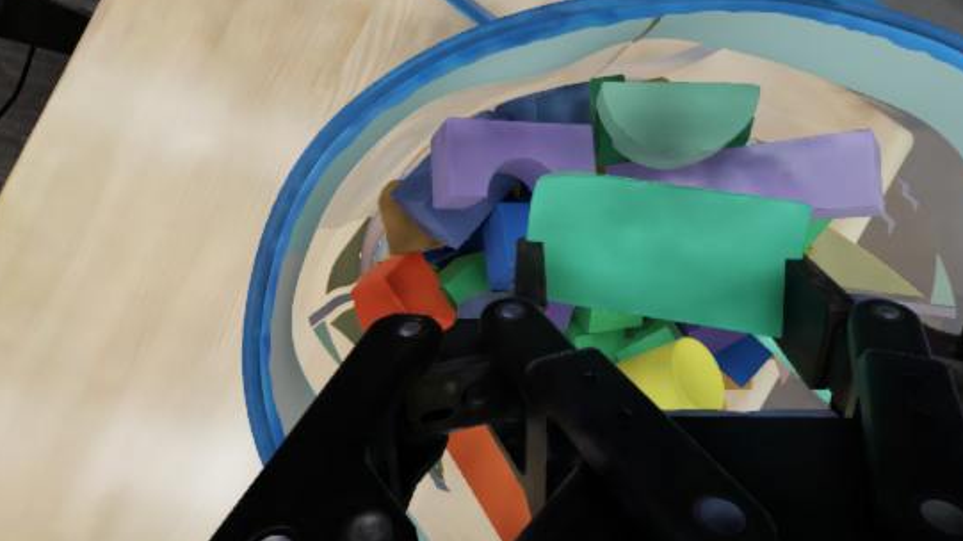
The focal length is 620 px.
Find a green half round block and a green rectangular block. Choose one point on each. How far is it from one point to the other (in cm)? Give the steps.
Green half round block: pixel (655, 114), depth ~ 29.1 cm
Green rectangular block: pixel (616, 269), depth ~ 15.1 cm
Difference in the image plane ~ 7.5 cm
Depth difference = 29.1 - 15.1 = 14.0 cm
Total distance = sqrt(difference in the image plane**2 + depth difference**2) = sqrt(7.5**2 + 14.0**2) = 15.9 cm
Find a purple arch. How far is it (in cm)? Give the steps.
Position in the image: (467, 159)
Edges: (431, 162), (594, 162)
Apparent span = 594 - 431 = 163 px
Actual span ~ 7.9 cm
Distance from the camera = focal length * actual span / apparent span = 620 * 7.9 / 163 = 30.0 cm
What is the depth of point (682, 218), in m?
0.15
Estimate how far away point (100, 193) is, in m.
0.43
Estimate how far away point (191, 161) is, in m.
0.44
